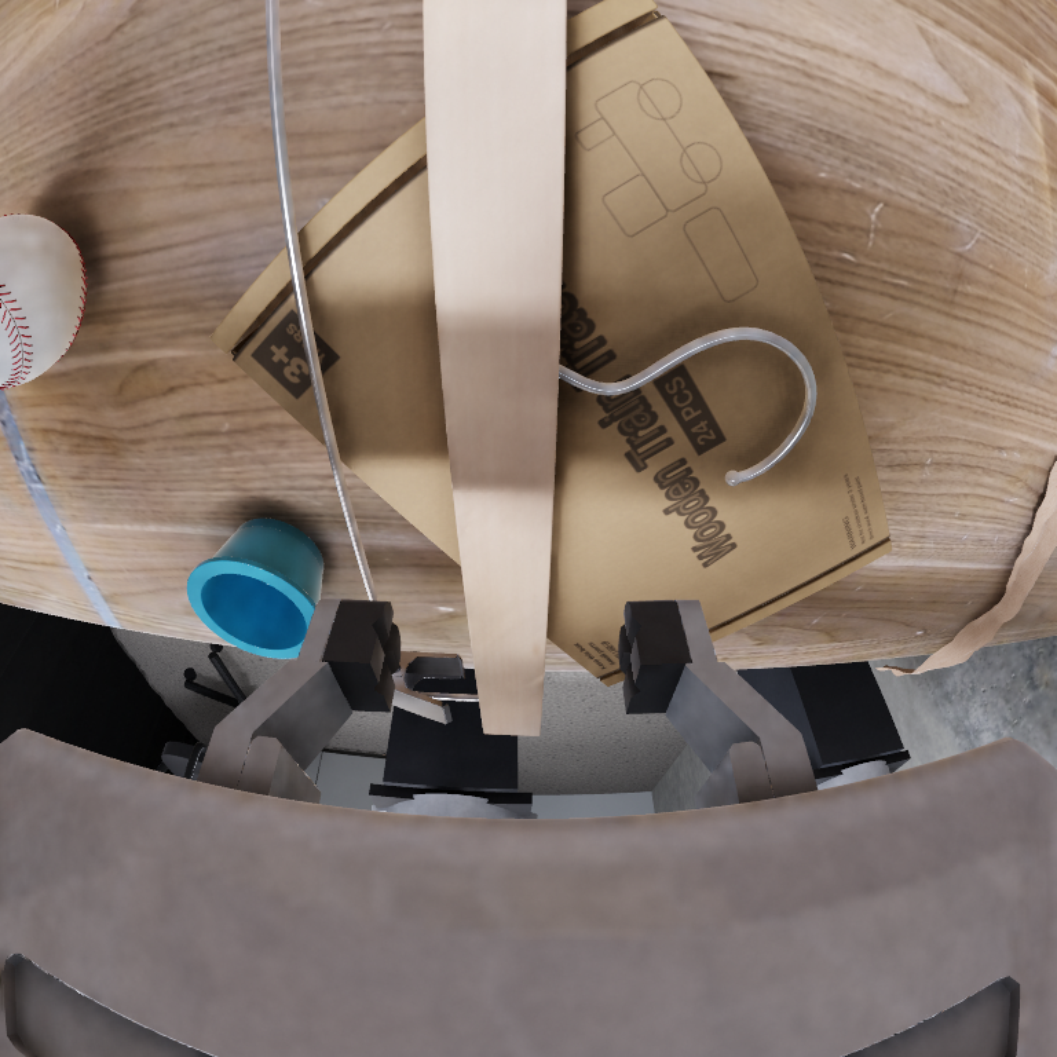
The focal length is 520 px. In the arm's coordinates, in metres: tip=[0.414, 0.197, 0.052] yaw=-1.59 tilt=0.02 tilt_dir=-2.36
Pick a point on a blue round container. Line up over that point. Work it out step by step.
Blue round container: pixel (248, 578)
Spot straight below the gripper: (510, 486)
Gap right in the image ≈ -0.155 m
Gap up in the image ≈ -0.114 m
Image right, in the arm's axes = (cos(yaw), sin(yaw)) = (cos(-1.59), sin(-1.59)) = (-0.019, -1.000)
Image up, in the arm's axes = (-sin(yaw), cos(yaw)) = (1.000, -0.019)
Move = gap right * image right + gap up * image up = -0.155 * (-0.019, -1.000) + (-0.114) * (1.000, -0.019) = (-0.111, 0.157) m
Goal = tip + move = (0.414, 0.197) + (-0.111, 0.157) = (0.303, 0.354) m
Distance to move = sqrt((-0.111)^2 + 0.157^2) = 0.192 m
Lined up before moving (within 0.02 m)? 0.192 >= 0.02, so no
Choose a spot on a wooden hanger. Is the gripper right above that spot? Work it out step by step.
Wooden hanger: pixel (471, 75)
Spot straight below the gripper: (510, 486)
Gap right in the image ≈ -0.005 m
Gap up in the image ≈ 0.102 m
Image right, in the arm's axes = (cos(yaw), sin(yaw)) = (cos(-1.59), sin(-1.59)) = (-0.019, -1.000)
Image up, in the arm's axes = (-sin(yaw), cos(yaw)) = (1.000, -0.019)
Move = gap right * image right + gap up * image up = -0.005 * (-0.019, -1.000) + 0.102 * (1.000, -0.019) = (0.102, 0.003) m
Goal = tip + move = (0.414, 0.197) + (0.102, 0.003) = (0.516, 0.200) m
Distance to move = sqrt(0.102^2 + 0.003^2) = 0.102 m
Lined up (within 0.02 m)? 0.102 >= 0.02, so no
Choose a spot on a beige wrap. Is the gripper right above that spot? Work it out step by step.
Beige wrap: pixel (1041, 541)
Spot straight below the gripper: (510, 486)
Gap right in the image ≈ 0.401 m
Gap up in the image ≈ -0.099 m
Image right, in the arm's axes = (cos(yaw), sin(yaw)) = (cos(-1.59), sin(-1.59)) = (-0.019, -1.000)
Image up, in the arm's axes = (-sin(yaw), cos(yaw)) = (1.000, -0.019)
Move = gap right * image right + gap up * image up = 0.401 * (-0.019, -1.000) + (-0.099) * (1.000, -0.019) = (-0.107, -0.399) m
Goal = tip + move = (0.414, 0.197) + (-0.107, -0.399) = (0.307, -0.202) m
Distance to move = sqrt((-0.107)^2 + (-0.399)^2) = 0.413 m
Lined up (within 0.02 m)? 0.413 >= 0.02, so no
